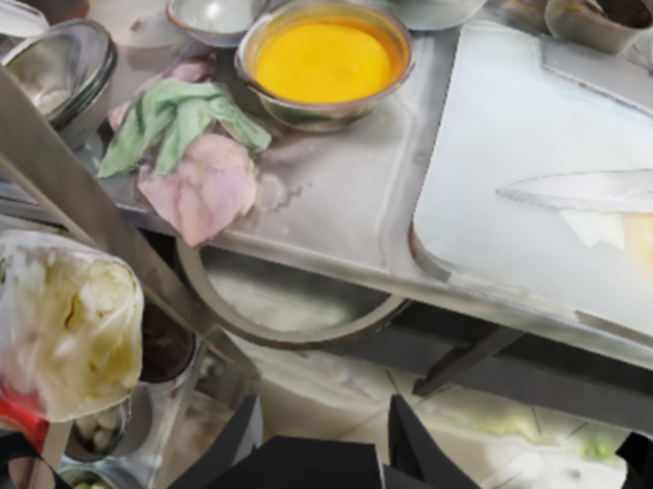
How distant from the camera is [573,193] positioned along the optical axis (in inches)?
15.60

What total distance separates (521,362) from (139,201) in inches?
23.45

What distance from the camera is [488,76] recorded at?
1.532ft

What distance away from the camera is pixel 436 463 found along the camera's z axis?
9.4 centimetres

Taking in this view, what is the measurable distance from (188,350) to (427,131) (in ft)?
1.723

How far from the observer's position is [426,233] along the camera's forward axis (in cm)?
38.1

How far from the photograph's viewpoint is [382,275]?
40.2 centimetres

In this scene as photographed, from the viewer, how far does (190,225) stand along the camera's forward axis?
0.408m

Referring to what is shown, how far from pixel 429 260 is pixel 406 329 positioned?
0.340 m

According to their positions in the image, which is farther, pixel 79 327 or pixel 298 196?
pixel 298 196

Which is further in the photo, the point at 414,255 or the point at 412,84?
the point at 412,84

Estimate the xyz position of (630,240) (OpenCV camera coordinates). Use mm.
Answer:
(292, -14, 382)

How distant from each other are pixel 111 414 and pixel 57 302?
0.378 meters

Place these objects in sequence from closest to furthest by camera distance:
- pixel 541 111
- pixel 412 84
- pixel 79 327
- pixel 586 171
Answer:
pixel 79 327
pixel 586 171
pixel 541 111
pixel 412 84

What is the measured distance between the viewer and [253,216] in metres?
0.422

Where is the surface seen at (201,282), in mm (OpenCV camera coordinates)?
(-168, 48, 605)

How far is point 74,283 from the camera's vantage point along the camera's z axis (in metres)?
0.370
